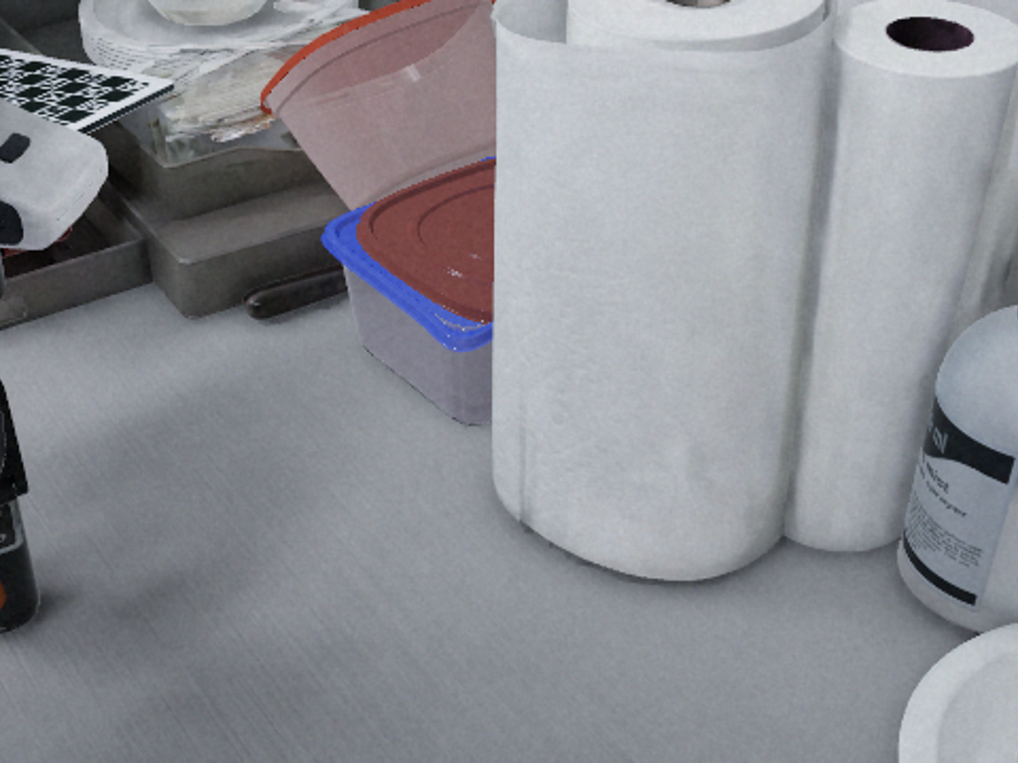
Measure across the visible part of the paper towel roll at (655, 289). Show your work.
Real size ≈ 15.4 cm
Edges: (494, 287), (807, 291)
Size in the image = sqrt((807 - 494)^2 + (291 - 287)^2) = 313 px
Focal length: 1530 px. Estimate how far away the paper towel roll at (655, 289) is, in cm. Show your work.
Distance from the camera = focal length * real size / size in the image = 1530 * 15.4 / 313 = 75.3 cm
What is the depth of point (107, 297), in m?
1.05
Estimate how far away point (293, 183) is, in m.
1.08
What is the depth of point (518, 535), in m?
0.85
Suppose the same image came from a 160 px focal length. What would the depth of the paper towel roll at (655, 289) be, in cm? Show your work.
Distance from the camera = focal length * real size / size in the image = 160 * 15.4 / 313 = 7.9 cm
